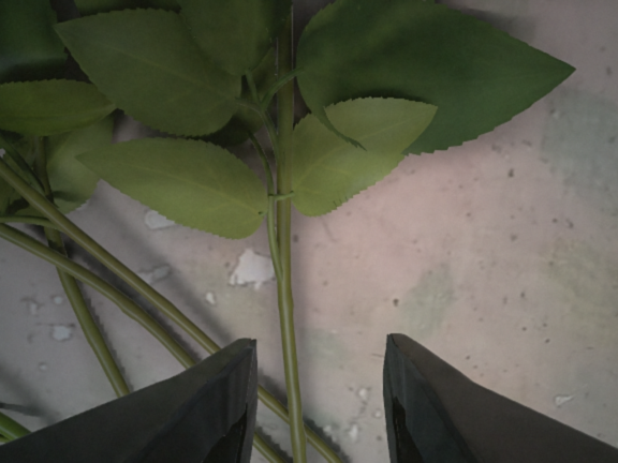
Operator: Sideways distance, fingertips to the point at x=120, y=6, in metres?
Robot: 0.052 metres to the left
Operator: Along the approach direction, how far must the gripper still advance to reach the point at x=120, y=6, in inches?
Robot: ~2.1 inches
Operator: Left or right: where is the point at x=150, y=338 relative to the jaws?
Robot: Left
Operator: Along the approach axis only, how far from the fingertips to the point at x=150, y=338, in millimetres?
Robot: ~72 millimetres
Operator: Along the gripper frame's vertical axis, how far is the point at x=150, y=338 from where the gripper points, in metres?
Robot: 0.038 metres down
